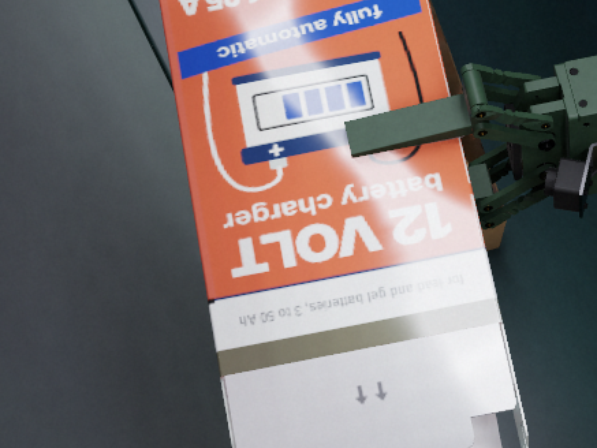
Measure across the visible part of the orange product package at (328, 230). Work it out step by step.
Actual span ≈ 16.2 cm
Endpoints: (199, 252), (475, 206)
Span in pixels = √((475 − 199)² + (252 − 206)²) = 280 px
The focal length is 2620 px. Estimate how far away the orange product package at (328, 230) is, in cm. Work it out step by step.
Distance from the camera = focal length × actual span ÷ span in pixels = 2620 × 16.2 ÷ 280 = 151.6 cm
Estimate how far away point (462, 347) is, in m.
1.470
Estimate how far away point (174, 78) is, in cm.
157.7
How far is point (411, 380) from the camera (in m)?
1.461
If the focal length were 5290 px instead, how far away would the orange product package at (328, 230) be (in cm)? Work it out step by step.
Distance from the camera = focal length × actual span ÷ span in pixels = 5290 × 16.2 ÷ 280 = 306.1 cm
